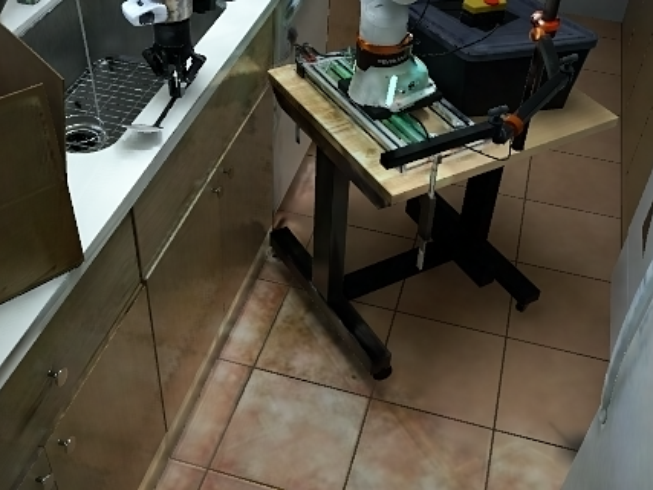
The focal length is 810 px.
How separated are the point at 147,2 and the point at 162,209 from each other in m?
0.41

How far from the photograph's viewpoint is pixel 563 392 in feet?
7.56

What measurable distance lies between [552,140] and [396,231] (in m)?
0.88

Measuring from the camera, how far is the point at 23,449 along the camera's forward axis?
1304mm

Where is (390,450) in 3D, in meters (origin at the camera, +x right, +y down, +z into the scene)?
(0.169, 0.542, 2.131)

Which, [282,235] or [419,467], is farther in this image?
[282,235]

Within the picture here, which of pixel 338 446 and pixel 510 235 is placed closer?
pixel 338 446

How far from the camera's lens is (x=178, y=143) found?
5.490ft

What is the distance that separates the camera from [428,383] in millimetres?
2303

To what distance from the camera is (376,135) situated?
190.5 cm

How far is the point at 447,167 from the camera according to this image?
74.18 inches

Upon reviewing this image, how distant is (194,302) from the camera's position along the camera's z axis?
2.00 metres

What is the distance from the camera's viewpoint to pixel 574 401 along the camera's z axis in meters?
2.28

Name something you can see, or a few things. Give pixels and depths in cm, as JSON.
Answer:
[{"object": "cabinet door", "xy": [120, 420], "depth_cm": 167.9}, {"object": "spoon", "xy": [139, 129], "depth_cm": 152.0}]

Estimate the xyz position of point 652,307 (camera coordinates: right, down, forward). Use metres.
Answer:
(0.553, 0.105, 1.381)

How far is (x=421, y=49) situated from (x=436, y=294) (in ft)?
2.75

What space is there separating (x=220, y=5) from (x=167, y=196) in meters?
0.63

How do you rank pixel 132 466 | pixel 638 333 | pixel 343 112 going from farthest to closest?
pixel 343 112 > pixel 132 466 > pixel 638 333
